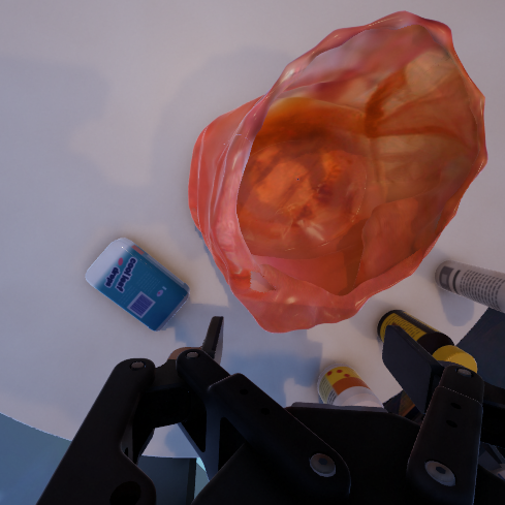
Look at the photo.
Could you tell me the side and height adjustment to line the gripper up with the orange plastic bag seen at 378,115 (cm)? Right 9.9 centimetres / up 15.3 centimetres
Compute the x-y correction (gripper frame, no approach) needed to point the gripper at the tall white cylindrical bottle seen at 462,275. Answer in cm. Right 22.5 centimetres / down 2.3 centimetres
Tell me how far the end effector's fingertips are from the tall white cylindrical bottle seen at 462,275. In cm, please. Around 28.8 centimetres
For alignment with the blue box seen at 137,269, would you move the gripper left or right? Left
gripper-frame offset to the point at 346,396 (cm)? Right 7.9 centimetres / down 15.1 centimetres / forward 13.3 centimetres
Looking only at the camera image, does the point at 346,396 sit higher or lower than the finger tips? Lower
